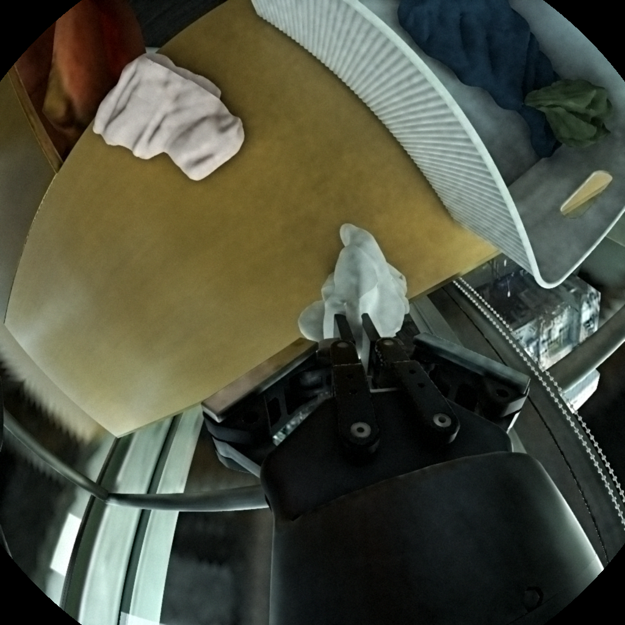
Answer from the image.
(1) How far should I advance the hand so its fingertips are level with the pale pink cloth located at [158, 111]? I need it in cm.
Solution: About 10.1 centimeters along the axis.
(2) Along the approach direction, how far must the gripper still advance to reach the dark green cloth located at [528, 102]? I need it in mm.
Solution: 67 millimeters.
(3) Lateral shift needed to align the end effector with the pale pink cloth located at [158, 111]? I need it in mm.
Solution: From here, 178 millimeters left.
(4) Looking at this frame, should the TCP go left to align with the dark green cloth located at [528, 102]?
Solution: No
